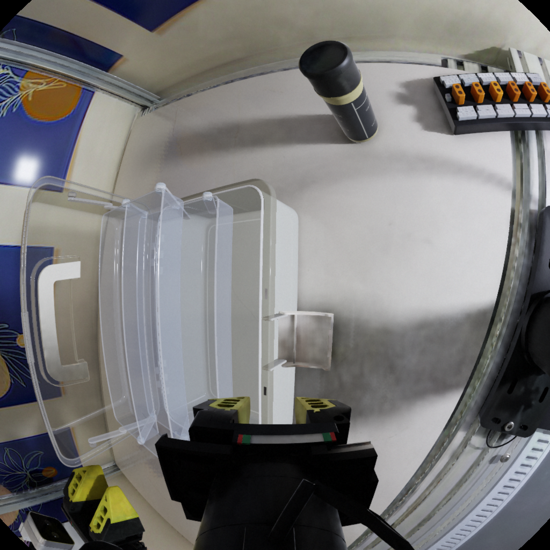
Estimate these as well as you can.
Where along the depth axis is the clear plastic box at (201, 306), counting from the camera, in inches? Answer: about 8.7 inches
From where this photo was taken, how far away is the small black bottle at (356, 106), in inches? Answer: about 6.4 inches
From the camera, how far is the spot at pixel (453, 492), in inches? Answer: about 6.2 inches
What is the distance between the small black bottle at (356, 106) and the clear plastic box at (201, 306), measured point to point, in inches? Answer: about 8.5 inches
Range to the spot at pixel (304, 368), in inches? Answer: about 9.9 inches
